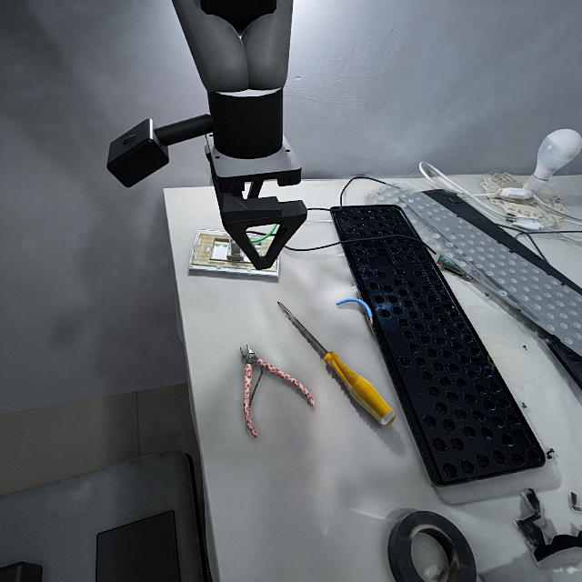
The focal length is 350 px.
(1) From the camera's point of view, is the large yellow screwdriver near (x=379, y=408) more than 20 in away? Answer yes or no.
Solution: no
(2) which of the translucent keyboard membrane near (x=527, y=292) and the black keyboard shell near (x=448, y=380) does the camera see from farther away
Solution: translucent keyboard membrane
(3) Guess how far the surface at (x=7, y=457) is from the lens. (in inches) No need to be exact.
Solution: 38
(4) Going by depth from the camera, is the surface at (x=260, y=147) the nearer one relative to the surface at (x=160, y=182)? Answer yes or no.
Solution: yes
(5) How far away does the surface at (x=91, y=369) sit from the point where this was shot in inches? No need to be exact.
Solution: 38
(6) Please tell me the depth of the surface at (x=522, y=567) as seen from the camera. (in inches) No need to be exact.
Solution: 12
